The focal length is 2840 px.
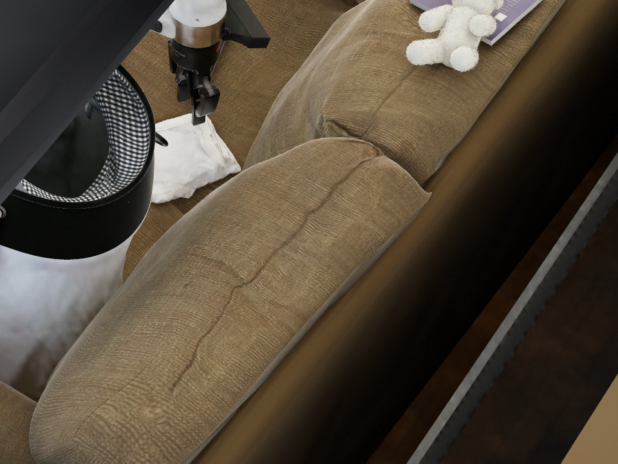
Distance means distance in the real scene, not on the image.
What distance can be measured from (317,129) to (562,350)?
0.939 meters

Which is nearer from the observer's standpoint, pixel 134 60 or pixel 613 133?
pixel 134 60

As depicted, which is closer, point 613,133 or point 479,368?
point 479,368

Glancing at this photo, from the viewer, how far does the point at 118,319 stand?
153.63 inches

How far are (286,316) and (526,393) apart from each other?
111.7cm

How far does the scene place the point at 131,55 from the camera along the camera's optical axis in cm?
460.8

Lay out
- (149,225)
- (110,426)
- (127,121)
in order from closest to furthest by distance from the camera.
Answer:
(110,426)
(127,121)
(149,225)

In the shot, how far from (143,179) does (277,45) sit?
794 millimetres

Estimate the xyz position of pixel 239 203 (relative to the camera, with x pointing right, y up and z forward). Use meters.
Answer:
(-0.098, 0.039, 4.002)

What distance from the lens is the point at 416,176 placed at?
407.5 centimetres

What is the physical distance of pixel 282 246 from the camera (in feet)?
12.891

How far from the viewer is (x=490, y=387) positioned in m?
4.863

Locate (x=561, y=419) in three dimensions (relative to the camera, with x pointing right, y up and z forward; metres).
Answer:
(0.432, -0.321, 4.855)

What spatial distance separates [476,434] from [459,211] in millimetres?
647

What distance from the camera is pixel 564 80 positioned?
4.472m

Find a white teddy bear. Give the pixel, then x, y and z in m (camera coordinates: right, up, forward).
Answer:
[472, 19], at (0.238, 0.310, 4.146)

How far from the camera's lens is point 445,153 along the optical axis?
412.1 cm

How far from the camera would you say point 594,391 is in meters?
4.897
